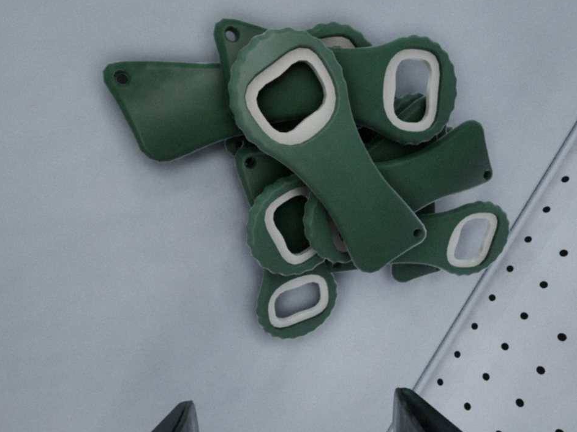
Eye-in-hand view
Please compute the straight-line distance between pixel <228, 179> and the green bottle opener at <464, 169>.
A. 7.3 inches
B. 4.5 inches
B. 4.5 inches

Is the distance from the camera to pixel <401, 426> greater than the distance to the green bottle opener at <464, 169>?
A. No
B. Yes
A. No

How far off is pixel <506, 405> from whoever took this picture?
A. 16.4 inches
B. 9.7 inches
B. 9.7 inches

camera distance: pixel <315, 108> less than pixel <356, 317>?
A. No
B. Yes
B. Yes

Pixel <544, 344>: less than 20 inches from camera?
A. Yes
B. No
A. Yes

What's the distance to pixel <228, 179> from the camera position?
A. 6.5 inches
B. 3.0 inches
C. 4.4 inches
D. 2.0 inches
A. 6.5 inches

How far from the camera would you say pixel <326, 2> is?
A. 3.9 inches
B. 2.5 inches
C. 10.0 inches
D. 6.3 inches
D. 6.3 inches

